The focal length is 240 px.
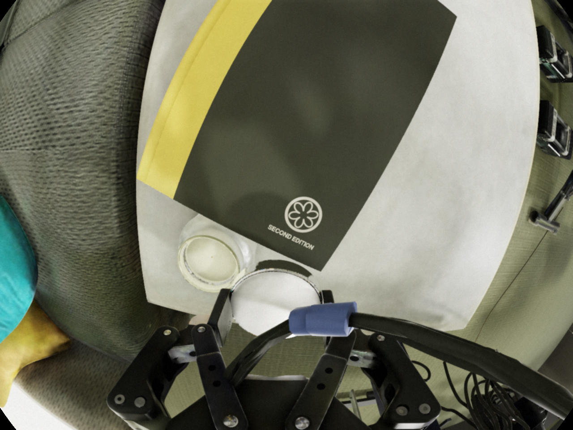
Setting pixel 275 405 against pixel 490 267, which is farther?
pixel 490 267

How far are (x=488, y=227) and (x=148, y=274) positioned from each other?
48.7 cm

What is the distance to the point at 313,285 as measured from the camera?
14.3cm

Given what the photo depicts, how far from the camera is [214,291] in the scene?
0.692 feet

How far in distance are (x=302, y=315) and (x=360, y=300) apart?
25.7cm

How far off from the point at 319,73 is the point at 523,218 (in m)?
1.265

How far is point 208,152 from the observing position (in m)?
0.148

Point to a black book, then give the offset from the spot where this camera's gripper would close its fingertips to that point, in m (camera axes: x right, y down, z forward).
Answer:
(337, 82), offset (0.040, -0.141, -0.031)

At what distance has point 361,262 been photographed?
27.2 cm

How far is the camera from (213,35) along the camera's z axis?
0.398ft

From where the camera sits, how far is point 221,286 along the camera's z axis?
21.6cm

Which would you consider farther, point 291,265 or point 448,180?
point 448,180

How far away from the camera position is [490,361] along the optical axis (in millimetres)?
29

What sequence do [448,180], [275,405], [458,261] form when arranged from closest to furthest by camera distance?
[275,405]
[448,180]
[458,261]

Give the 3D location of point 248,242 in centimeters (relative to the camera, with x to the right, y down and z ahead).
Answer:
(-3.5, 2.6, 21.9)

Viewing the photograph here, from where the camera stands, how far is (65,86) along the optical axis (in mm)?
226

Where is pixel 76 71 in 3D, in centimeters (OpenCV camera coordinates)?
(-33.5, -22.9, 22.4)

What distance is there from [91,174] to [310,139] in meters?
0.333
